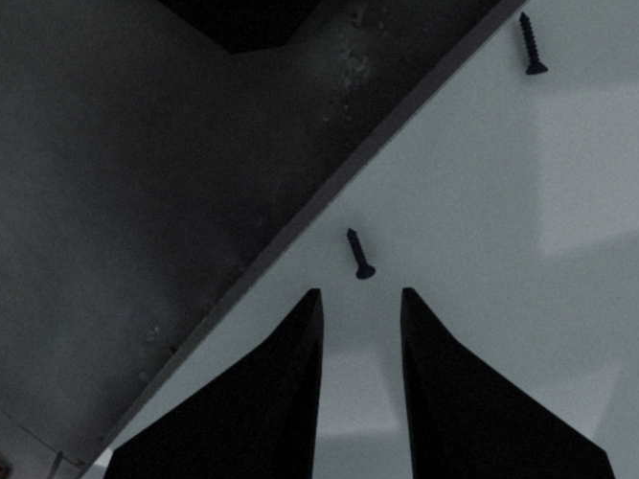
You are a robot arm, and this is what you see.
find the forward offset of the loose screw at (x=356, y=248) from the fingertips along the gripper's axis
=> 2.0 centimeters or so.
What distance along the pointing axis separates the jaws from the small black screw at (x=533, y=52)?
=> 2.5 centimeters more.
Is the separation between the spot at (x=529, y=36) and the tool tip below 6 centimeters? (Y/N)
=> N.
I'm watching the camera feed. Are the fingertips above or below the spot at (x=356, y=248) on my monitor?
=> In the frame, the fingertips are below the spot at (x=356, y=248).
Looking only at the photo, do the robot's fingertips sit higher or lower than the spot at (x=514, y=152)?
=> In the photo, the robot's fingertips appear lower than the spot at (x=514, y=152).
